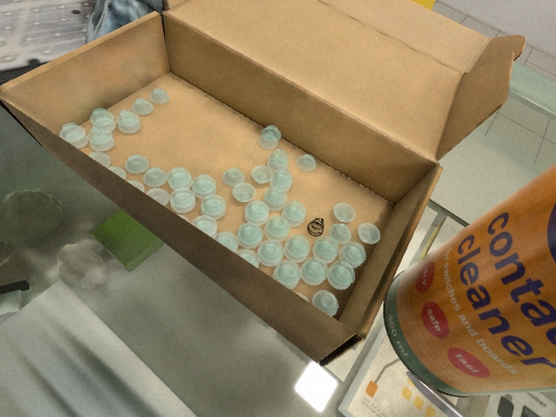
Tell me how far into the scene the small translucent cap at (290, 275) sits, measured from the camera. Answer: 14.7 cm
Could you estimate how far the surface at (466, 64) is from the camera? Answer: 22.2 cm
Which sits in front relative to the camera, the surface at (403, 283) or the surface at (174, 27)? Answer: The surface at (403, 283)
